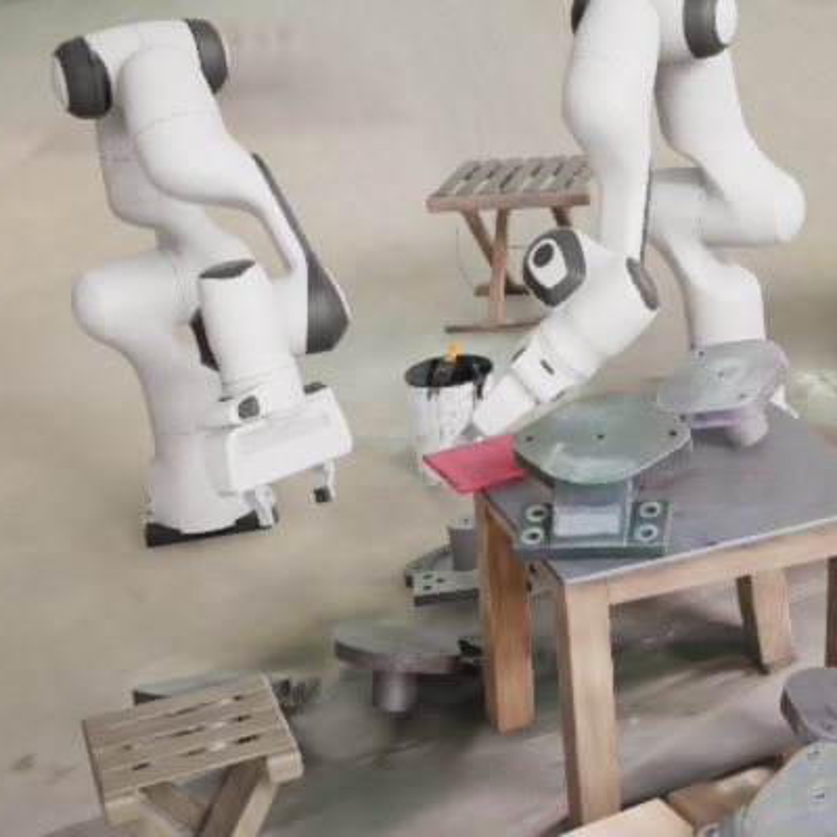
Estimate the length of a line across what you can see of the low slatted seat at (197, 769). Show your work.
Physical size ≈ 17.1 cm
Endpoints: (98, 795), (296, 744)
Size in the image = √((296 - 98)² + (795 - 744)²) = 204 px
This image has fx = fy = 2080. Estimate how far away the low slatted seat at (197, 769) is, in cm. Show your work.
Depth = focal length · physical size / size in the image = 2080 · 17.1 / 204 = 174.4 cm
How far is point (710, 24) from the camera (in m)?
2.597
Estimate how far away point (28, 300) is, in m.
4.038
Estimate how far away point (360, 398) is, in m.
3.335
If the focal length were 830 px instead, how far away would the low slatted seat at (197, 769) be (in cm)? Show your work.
Depth = focal length · physical size / size in the image = 830 · 17.1 / 204 = 69.6 cm
